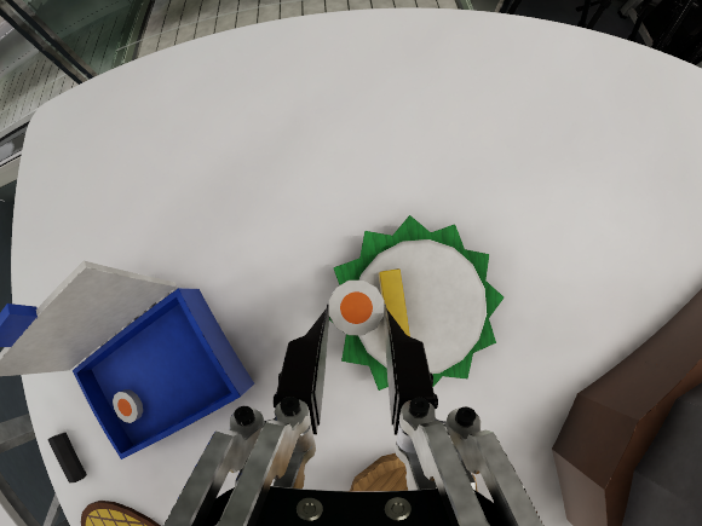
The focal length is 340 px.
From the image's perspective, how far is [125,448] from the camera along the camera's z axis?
18.9 cm

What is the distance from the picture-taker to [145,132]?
0.758ft

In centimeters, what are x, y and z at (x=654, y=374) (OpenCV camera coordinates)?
(21.6, 8.1, 16.4)

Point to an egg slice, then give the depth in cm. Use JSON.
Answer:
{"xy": [356, 296], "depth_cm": 14.5}

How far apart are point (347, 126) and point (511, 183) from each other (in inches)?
4.92

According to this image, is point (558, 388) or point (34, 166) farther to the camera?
point (34, 166)

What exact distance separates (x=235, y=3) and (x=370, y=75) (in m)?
0.820

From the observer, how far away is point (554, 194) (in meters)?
0.221

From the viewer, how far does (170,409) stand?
20.1cm

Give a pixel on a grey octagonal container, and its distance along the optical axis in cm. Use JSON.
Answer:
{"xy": [682, 466], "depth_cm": 10.1}

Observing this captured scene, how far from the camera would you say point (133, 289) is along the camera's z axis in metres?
0.156

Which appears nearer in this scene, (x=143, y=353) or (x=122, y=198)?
(x=143, y=353)

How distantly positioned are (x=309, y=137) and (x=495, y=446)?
217mm

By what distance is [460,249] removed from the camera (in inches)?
7.70

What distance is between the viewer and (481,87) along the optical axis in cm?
22.9

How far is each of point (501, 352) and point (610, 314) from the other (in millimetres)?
105

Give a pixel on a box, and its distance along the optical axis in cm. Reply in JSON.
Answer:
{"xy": [201, 365], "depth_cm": 20.3}

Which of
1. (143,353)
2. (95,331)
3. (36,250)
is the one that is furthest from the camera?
(36,250)

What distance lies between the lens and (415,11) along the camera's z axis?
0.774ft

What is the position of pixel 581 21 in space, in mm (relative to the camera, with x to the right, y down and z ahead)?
(810, -858, 782)
